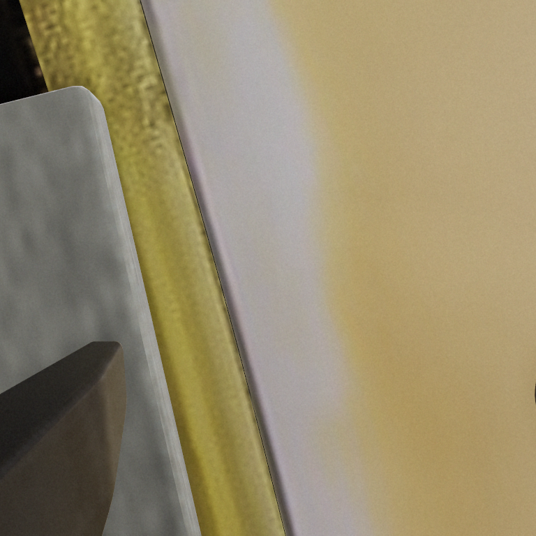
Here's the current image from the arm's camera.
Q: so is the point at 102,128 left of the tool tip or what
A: Yes.
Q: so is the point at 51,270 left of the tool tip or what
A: Yes.
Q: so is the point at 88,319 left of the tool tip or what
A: Yes.
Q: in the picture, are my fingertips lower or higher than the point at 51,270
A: In the picture, the fingertips appear lower than the point at 51,270.
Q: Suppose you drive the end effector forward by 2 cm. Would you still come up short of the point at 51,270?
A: Yes.
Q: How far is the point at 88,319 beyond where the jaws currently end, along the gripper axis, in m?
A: Around 0.036 m to go.
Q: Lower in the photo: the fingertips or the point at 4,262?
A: In the photo, the fingertips appear lower than the point at 4,262.
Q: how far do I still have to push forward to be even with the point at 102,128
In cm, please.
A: 5.5 cm more.
